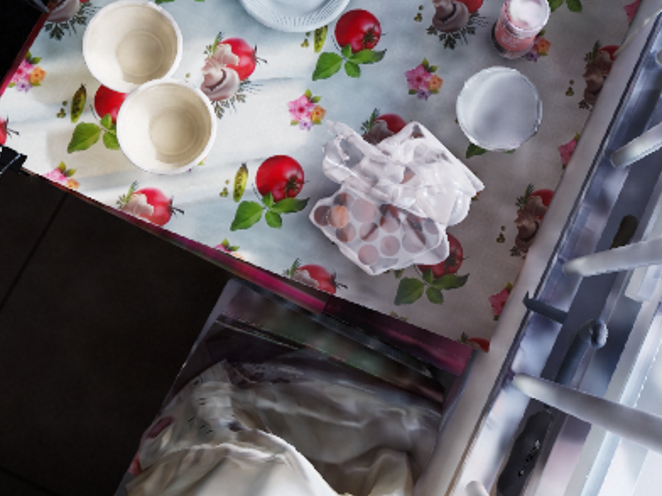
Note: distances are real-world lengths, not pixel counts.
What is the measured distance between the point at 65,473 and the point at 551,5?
4.640 ft

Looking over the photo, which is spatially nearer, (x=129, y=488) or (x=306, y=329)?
(x=129, y=488)

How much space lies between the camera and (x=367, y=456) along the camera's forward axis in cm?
126.2

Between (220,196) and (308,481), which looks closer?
(308,481)

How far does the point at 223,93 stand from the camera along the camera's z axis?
1260mm

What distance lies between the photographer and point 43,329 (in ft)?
6.43

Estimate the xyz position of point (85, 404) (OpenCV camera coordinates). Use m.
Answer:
(-0.518, 0.330, 1.946)

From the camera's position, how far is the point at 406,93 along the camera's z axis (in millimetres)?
1247

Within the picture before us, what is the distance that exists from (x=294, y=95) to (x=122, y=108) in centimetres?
24.0

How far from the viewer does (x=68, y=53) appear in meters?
1.27

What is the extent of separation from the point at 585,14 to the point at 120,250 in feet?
3.86

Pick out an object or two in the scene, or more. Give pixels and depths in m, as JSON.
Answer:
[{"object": "beige bowl", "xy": [159, 125], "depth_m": 1.253}]

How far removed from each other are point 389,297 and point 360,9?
438 mm

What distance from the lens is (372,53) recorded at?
125.1cm

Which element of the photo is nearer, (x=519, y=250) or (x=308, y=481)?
(x=308, y=481)

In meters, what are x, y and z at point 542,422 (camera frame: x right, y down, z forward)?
(0.245, 0.201, 0.964)

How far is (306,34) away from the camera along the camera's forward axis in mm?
1259

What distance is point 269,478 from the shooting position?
0.83m
